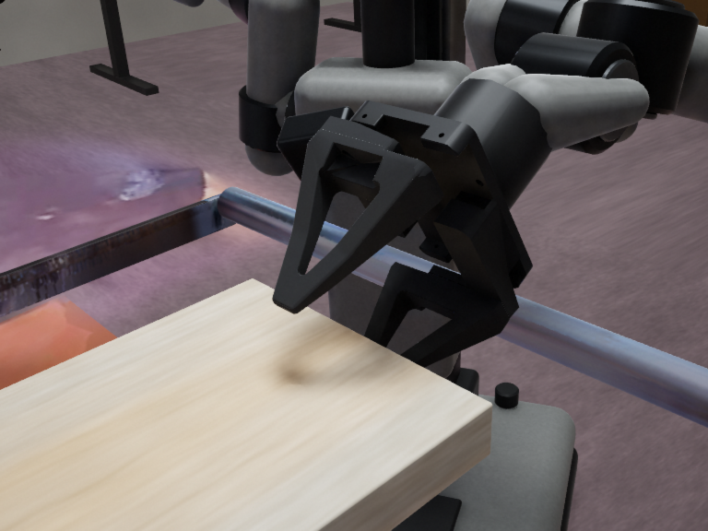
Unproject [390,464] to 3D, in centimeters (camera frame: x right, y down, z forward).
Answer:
(1.3, 7.1, 29.1)

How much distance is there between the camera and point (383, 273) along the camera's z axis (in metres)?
0.49

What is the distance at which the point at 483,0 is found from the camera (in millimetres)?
808

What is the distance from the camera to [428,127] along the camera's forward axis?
344 mm

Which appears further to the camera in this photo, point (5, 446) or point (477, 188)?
point (477, 188)

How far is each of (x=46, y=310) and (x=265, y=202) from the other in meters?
1.71

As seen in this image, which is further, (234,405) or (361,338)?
(361,338)

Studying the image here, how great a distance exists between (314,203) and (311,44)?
0.65 m

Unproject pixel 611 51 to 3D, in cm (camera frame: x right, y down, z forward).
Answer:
(12.9, -10.7, 40.6)

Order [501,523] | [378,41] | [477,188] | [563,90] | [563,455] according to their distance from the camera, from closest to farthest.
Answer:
[477,188] < [563,90] < [378,41] < [501,523] < [563,455]

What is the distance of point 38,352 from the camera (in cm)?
193.3

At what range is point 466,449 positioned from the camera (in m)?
0.32

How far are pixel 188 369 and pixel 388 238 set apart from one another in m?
0.10

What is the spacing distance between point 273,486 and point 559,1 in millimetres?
628

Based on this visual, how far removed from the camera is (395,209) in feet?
1.05

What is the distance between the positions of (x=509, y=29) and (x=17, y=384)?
602 mm

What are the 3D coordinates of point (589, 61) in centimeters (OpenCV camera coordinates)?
(11.6, -10.1, 40.2)

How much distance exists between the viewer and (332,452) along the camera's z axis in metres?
0.30

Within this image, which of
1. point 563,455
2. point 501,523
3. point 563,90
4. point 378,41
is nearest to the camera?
point 563,90

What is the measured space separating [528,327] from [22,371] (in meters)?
1.69

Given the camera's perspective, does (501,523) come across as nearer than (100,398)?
No

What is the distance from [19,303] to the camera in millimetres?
520

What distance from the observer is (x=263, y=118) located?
982mm
